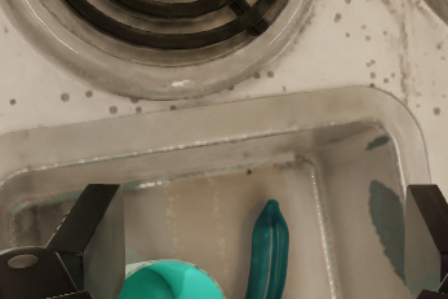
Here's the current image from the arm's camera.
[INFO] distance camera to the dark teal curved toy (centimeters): 36.7
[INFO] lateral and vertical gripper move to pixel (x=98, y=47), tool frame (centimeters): left: 6.2, up: 1.2
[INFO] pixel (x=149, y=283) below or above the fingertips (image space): below
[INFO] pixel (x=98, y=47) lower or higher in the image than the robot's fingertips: higher
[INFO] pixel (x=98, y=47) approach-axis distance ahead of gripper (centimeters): 12.2
